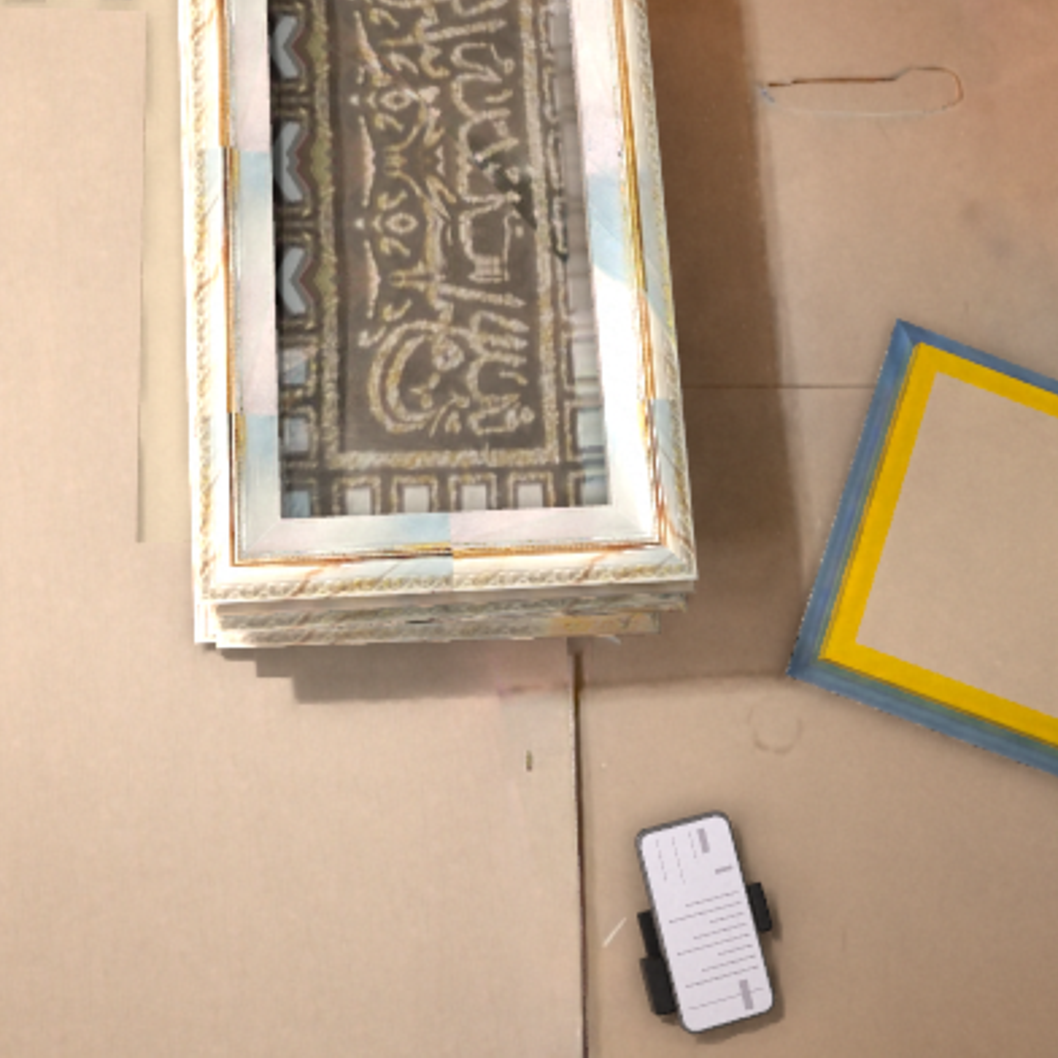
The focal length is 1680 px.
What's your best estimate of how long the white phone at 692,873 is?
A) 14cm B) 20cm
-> A)
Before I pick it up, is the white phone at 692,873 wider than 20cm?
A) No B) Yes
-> A)
